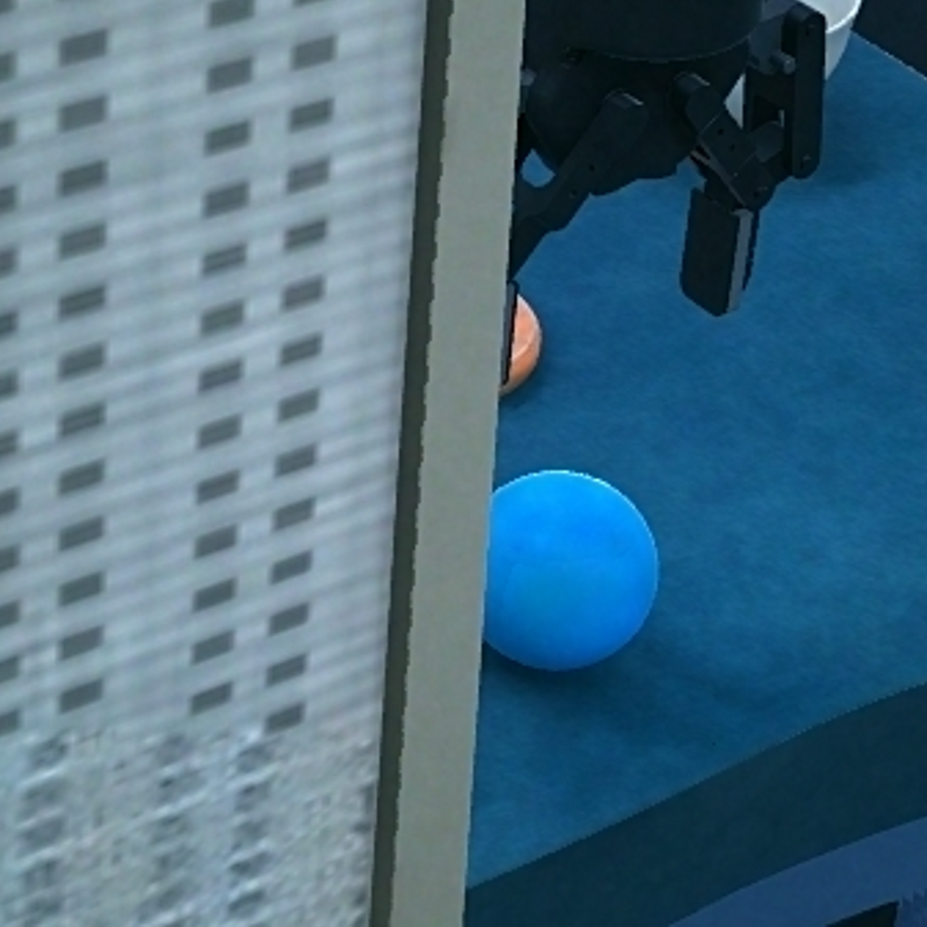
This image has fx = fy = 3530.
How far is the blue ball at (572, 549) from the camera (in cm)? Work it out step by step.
Real size ≈ 6.3 cm
Endpoints: (565, 670), (578, 473)
Size in the image = √((578 - 565)² + (670 - 473)²) = 197 px
Depth = focal length · real size / size in the image = 3530 · 6.3 / 197 = 112.9 cm
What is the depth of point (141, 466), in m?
0.819
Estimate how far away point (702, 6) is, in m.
1.002
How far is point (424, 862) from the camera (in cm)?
94.6
